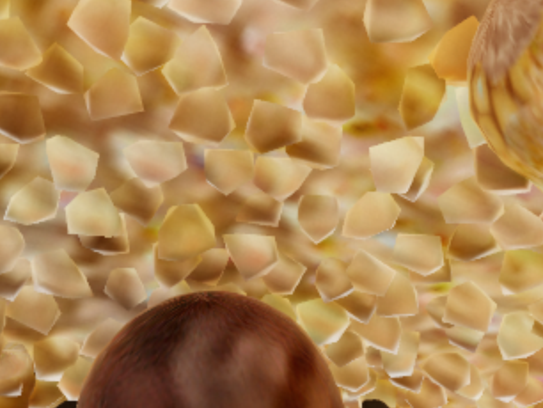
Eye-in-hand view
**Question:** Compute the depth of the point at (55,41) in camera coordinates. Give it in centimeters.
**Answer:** About 9.2 cm.

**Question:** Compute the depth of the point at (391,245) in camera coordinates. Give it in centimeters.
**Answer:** About 11.3 cm.

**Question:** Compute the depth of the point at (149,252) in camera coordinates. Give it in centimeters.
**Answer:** About 11.4 cm.

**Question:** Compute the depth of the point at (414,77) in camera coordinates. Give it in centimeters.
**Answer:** About 8.6 cm.

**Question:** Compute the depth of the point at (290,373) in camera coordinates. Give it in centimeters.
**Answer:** About 9.5 cm.

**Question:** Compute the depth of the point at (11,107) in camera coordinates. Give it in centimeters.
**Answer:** About 8.9 cm.

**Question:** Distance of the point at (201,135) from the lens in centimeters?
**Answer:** About 9.4 cm from the camera.

